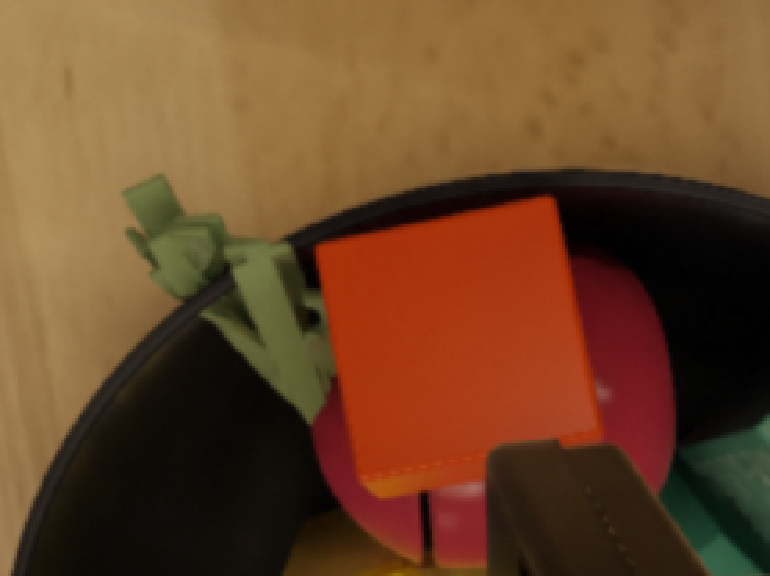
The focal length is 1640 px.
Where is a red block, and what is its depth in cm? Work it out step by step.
Position in the image: (458, 294)
Endpoints: (338, 374), (581, 323)
Size in the image = sqrt((581 - 338)^2 + (374 - 323)^2) = 248 px
Physical size: about 3.2 cm
Depth = focal length * physical size / size in the image = 1640 * 3.2 / 248 = 21.2 cm
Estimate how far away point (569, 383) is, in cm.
21.1
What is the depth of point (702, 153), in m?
0.281
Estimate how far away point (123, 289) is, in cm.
30.0
